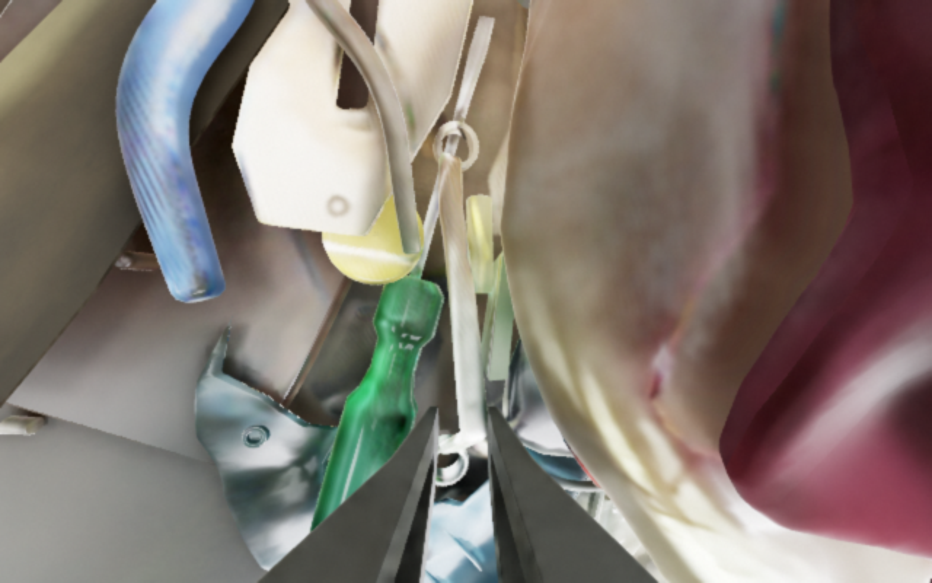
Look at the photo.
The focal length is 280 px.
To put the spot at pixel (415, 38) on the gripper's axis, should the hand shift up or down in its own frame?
up
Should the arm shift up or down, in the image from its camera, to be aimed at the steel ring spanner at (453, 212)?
up
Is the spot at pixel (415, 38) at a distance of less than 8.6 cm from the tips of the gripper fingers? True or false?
false
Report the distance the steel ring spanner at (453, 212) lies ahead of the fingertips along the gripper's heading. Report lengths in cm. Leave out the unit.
2
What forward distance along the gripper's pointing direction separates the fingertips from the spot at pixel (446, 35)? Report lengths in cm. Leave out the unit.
4
